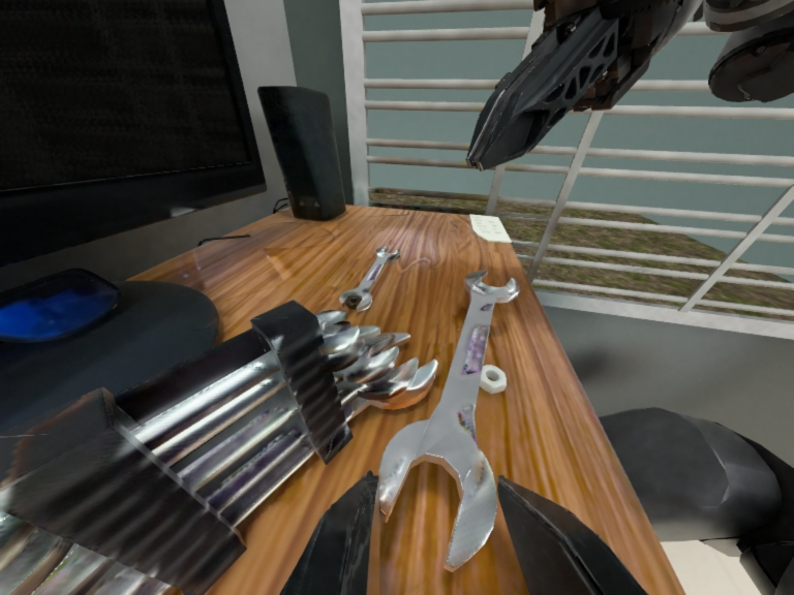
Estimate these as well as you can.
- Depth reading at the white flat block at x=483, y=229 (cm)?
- 36.9 centimetres
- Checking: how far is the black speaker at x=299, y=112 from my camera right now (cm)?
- 29.4 centimetres
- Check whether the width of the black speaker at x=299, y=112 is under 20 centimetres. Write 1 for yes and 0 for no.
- 1
